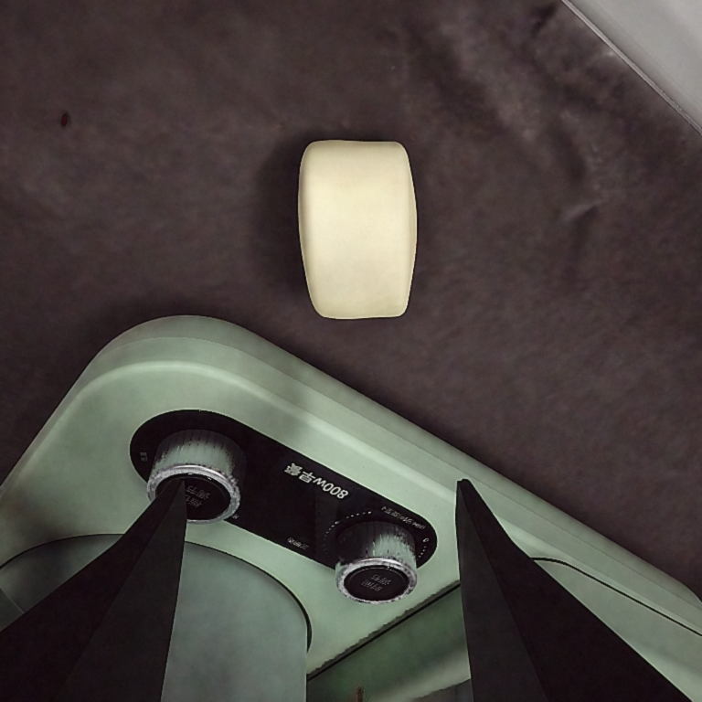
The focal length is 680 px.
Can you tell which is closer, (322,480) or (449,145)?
(449,145)

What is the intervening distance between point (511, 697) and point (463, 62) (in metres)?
0.183

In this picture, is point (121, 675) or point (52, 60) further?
point (52, 60)

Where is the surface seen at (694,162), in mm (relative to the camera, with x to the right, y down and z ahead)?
(121, -67, 240)

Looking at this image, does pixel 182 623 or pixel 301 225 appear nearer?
pixel 301 225

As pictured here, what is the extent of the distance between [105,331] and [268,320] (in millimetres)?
69

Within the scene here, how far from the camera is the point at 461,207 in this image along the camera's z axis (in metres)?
0.251

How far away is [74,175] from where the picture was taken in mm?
242

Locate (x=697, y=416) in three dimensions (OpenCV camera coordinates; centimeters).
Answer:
(16.3, 3.1, 31.9)

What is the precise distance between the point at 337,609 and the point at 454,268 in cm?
16.9

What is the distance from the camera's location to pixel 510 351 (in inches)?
11.57

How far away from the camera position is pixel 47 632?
0.115 meters

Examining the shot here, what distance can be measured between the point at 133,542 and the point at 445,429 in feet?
0.670

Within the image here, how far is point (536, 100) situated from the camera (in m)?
0.226

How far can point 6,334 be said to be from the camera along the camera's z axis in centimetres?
28.8

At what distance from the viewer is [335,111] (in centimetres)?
22.8

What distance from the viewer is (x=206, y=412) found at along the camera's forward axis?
238 millimetres
